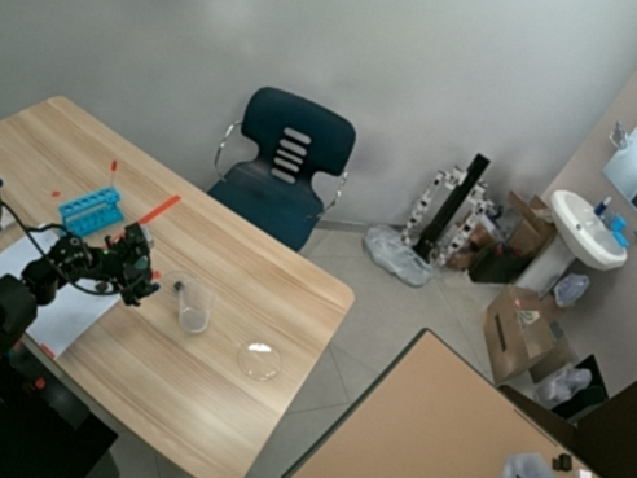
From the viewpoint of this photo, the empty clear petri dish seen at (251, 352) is 84.9 centimeters away.
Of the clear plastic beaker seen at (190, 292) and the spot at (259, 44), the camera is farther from the spot at (259, 44).
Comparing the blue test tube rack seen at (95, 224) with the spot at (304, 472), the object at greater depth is the blue test tube rack seen at (95, 224).
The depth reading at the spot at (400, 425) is 81.5 centimeters.
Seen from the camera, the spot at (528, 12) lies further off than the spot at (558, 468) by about 74.5 centimeters.
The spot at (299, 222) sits 166.8 centimeters from the camera.
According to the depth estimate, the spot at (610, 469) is 95.0 centimeters from the camera.
